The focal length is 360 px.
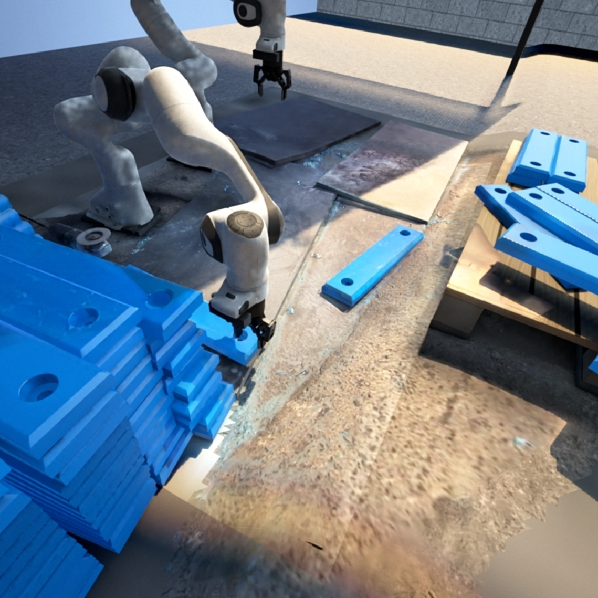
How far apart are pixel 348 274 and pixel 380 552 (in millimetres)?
763

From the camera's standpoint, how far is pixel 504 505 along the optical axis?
24.45 inches

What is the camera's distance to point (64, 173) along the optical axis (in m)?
1.56

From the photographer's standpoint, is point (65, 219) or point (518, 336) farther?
point (65, 219)

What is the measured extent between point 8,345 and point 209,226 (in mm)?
381

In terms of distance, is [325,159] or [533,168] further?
[325,159]

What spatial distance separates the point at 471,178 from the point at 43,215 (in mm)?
1826

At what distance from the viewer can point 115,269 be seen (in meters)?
0.68

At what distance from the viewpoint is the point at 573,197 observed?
1088mm

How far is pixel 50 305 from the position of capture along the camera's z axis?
548 mm

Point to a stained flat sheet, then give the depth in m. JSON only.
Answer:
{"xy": [399, 180], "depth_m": 1.679}

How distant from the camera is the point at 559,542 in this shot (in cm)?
58.5

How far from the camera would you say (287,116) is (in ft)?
7.27

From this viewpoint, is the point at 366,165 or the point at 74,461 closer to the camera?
the point at 74,461

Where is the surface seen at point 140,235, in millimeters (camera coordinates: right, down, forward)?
(-550, -220, 1277)

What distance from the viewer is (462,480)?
0.65 m

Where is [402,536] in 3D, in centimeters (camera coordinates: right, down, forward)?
(17.1, 38.9, 57.5)

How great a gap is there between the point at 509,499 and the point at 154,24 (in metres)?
1.78
